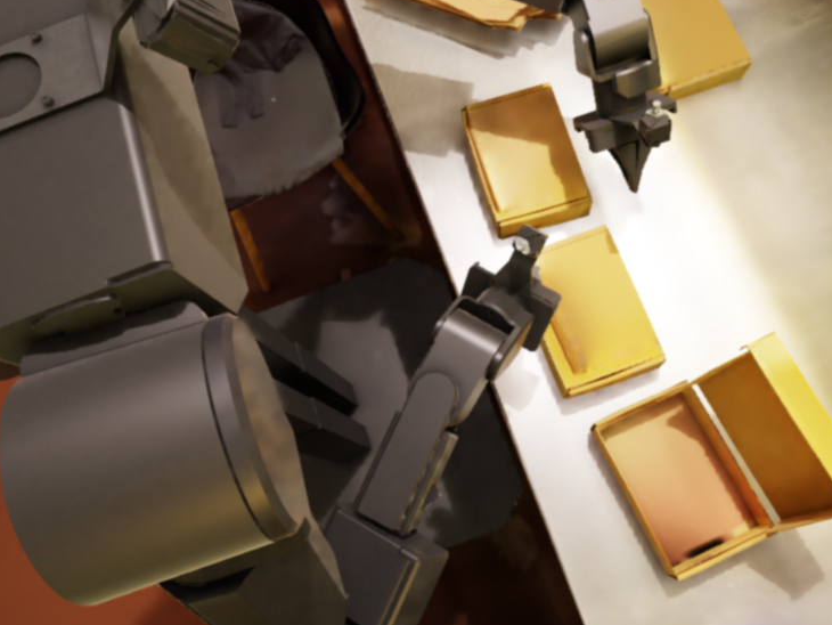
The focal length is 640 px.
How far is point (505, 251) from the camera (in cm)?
85.4
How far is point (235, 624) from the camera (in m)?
0.393
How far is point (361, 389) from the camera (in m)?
1.339
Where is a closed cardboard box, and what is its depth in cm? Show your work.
Location: (532, 139)
Endpoints: (506, 94), (546, 226)
Size in the image = √((546 − 506)² + (226 − 94)²) = 138 px
True size ≈ 19.2 cm
Distance = focal length × true size ÷ size in the image = 640 × 19.2 ÷ 138 = 89.0 cm
